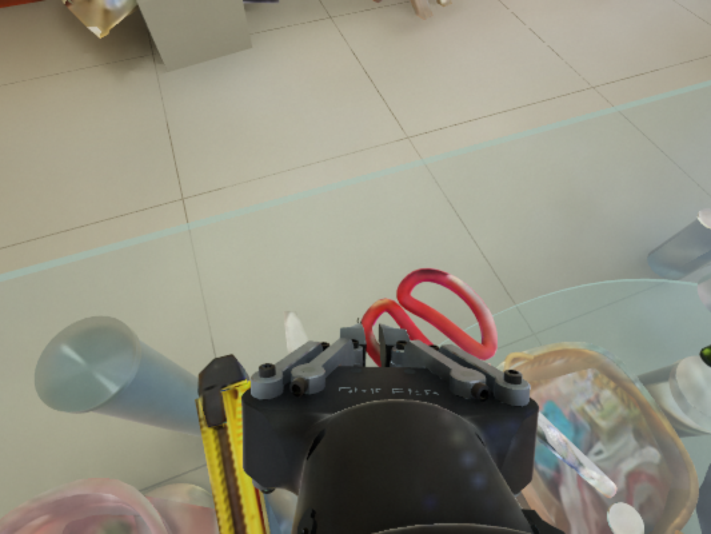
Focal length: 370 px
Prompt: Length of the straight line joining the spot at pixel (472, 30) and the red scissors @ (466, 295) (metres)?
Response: Straight line: 1.317 metres.

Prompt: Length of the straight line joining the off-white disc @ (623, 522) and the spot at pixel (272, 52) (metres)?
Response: Straight line: 1.304 metres.

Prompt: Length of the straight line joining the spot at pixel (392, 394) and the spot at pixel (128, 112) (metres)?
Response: Straight line: 1.183 metres.

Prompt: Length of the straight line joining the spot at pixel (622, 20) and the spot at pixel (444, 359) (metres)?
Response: Straight line: 1.675 metres.

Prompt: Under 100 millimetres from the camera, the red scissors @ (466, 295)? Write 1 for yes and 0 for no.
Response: 0

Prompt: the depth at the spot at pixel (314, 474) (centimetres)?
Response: The camera is 7.8 centimetres from the spot at pixel (314, 474).

